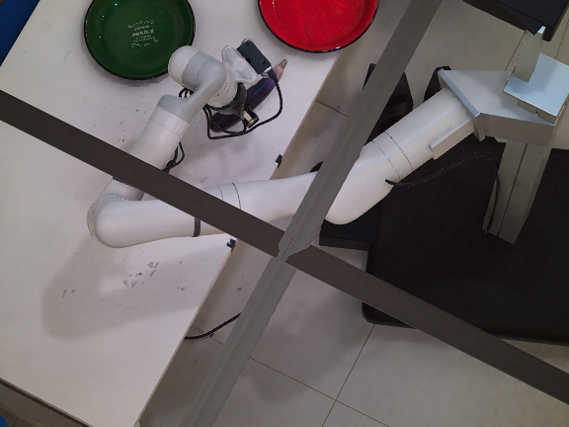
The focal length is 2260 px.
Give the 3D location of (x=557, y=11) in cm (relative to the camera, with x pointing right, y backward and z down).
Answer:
(47.2, -390.2, -34.9)

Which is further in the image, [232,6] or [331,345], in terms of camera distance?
[331,345]

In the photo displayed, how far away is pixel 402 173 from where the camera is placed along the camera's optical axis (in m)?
4.206

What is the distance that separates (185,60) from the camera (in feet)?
13.469

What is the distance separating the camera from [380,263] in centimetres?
490.1

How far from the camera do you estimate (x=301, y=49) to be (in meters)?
4.559

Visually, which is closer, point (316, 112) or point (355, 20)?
point (355, 20)

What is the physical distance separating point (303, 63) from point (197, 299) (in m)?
0.540

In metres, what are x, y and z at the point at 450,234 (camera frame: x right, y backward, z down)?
(0.362, -4.921, 0.046)

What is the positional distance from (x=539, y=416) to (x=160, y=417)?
2.711 ft

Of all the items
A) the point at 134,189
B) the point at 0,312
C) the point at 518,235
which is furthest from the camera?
the point at 518,235

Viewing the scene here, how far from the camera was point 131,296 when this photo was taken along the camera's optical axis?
4.442 meters

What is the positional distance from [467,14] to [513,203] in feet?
2.263

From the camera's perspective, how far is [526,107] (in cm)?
417.1

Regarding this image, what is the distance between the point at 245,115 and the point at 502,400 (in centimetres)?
97.2

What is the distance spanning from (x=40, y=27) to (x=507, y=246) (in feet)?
3.681

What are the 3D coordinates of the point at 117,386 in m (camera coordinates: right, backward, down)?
(-0.325, -4.387, 0.337)

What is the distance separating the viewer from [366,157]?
4.184 m

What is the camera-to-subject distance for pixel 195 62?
410.2 centimetres

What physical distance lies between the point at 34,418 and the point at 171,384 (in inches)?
12.38

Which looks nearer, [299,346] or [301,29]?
[301,29]

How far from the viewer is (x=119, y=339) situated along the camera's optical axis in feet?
14.487

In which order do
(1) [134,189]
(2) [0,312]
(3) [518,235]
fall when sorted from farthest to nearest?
(3) [518,235] > (2) [0,312] > (1) [134,189]
